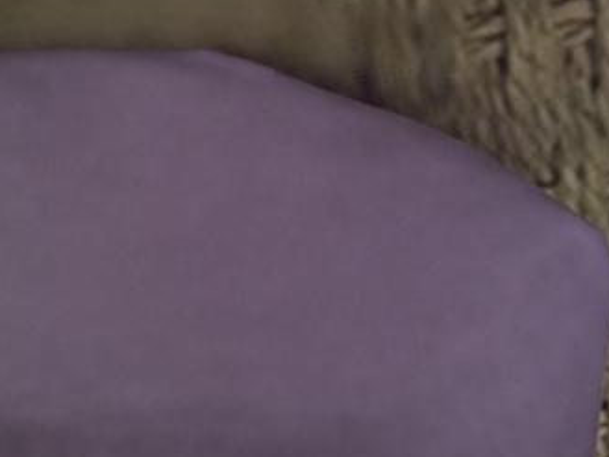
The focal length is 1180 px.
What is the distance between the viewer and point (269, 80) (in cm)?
14.2

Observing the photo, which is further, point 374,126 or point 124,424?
point 374,126

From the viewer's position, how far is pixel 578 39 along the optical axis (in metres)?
0.15

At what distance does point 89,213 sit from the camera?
12.5 cm

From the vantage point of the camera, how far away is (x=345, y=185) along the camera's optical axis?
0.420 feet

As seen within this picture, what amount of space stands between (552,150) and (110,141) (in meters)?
0.06

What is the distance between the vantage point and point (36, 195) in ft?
0.41

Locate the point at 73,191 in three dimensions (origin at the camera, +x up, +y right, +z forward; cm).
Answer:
(0.4, -2.5, 12.7)

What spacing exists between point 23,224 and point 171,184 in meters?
0.02

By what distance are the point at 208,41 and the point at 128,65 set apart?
0.45 inches

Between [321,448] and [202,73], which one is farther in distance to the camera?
[202,73]

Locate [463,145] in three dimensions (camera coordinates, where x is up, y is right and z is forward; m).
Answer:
(0.009, 0.018, 0.133)

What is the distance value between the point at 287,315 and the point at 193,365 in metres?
0.01

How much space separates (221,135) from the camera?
0.13 m

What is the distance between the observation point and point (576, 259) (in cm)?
12.0

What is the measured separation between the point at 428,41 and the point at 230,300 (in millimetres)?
48

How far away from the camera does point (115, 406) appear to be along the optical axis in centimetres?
11.3

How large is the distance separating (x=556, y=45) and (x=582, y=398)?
5.0 cm

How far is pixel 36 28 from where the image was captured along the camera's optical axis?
0.14 metres

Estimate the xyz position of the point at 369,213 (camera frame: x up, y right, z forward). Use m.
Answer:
(0.002, 0.007, 0.125)
